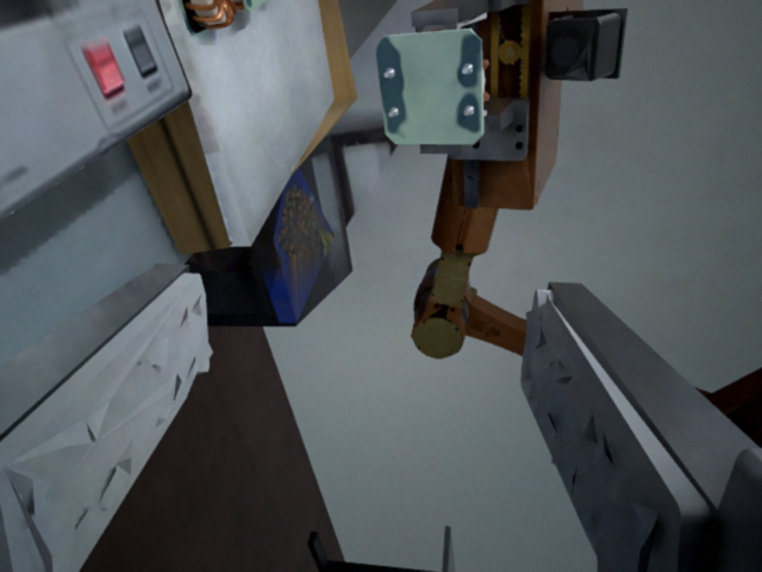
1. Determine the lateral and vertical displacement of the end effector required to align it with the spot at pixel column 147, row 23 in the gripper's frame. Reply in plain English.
To line the gripper up with the spot at pixel column 147, row 23 in its own frame, it should move 106 mm left and 55 mm up.
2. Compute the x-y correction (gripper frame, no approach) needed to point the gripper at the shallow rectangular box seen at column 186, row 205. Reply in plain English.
It's 125 mm left and 41 mm down in the gripper's frame.
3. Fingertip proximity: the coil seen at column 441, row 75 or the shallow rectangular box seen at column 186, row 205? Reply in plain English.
Nearer: the coil
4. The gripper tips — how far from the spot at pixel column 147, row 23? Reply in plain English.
Roughly 223 mm.
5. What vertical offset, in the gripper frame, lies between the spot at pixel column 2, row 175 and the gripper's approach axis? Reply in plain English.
It's 4 mm up.
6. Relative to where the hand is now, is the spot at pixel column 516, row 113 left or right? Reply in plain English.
I'm going with right.
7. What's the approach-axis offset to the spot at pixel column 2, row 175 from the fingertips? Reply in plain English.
About 94 mm along the axis.
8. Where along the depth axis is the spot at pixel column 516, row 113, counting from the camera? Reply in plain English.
Depth: 237 mm.
